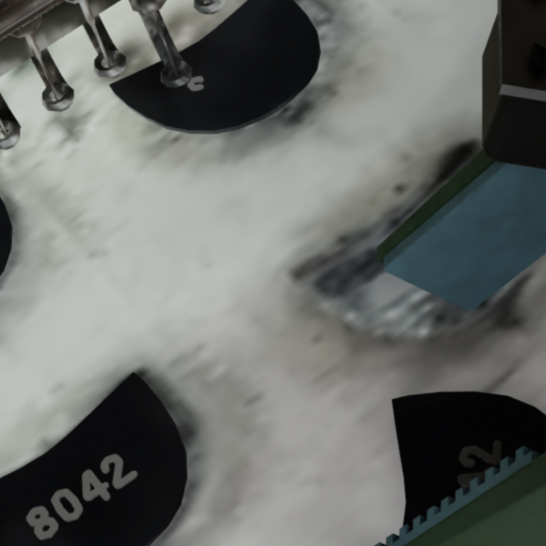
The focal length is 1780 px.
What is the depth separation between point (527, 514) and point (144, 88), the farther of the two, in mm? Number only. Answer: 173
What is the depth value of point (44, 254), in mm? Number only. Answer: 433
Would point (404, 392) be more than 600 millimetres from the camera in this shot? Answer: nope
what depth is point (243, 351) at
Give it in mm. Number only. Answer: 399
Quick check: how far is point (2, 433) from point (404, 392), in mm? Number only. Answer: 92
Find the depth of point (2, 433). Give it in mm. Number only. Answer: 401
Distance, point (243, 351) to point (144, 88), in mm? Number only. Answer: 93
